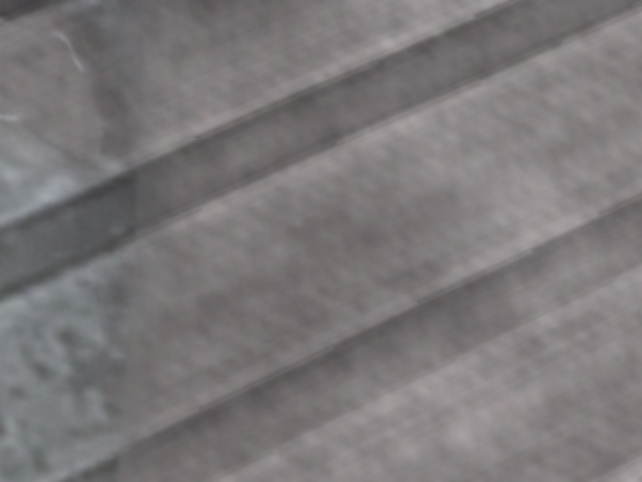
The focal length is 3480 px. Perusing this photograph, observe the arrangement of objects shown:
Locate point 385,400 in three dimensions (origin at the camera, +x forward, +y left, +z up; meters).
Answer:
(0.572, -0.011, -0.026)

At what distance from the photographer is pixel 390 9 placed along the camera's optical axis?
2.016ft

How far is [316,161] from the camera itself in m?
0.593

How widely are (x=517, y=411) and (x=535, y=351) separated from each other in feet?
0.043

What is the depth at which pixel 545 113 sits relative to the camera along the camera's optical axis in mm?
615

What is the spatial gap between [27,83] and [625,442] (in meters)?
0.117

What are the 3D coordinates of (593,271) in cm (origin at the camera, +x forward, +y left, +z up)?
(60.0, -4.7, -0.5)

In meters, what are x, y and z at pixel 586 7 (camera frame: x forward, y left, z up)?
(0.630, -0.048, 0.042)

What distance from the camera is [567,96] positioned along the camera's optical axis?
0.618 meters

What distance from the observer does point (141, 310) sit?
56.8 cm

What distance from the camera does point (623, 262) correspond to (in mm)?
603

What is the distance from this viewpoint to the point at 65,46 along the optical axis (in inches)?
23.15

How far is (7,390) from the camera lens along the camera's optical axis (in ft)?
1.813

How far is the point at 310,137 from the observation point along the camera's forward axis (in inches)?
23.44

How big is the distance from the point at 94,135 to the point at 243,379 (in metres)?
0.050
